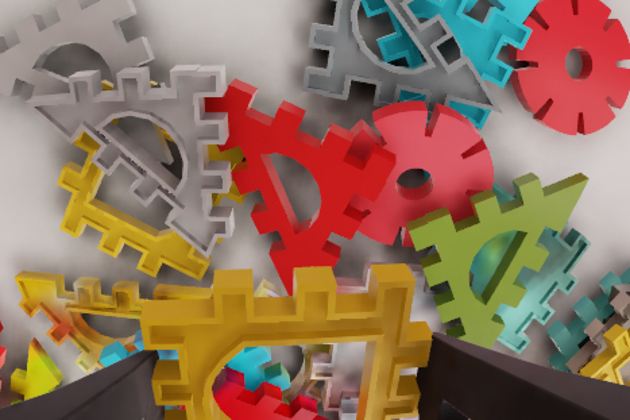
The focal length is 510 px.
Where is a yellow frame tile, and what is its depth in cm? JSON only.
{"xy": [230, 312], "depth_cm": 8.5}
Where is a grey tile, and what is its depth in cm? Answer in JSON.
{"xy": [176, 101], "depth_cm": 11.9}
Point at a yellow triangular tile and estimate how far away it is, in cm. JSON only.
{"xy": [61, 304], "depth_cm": 15.5}
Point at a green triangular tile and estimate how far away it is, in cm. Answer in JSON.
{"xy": [457, 251], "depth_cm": 13.5}
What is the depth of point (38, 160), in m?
0.144
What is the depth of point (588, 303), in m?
0.158
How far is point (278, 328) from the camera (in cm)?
8.7
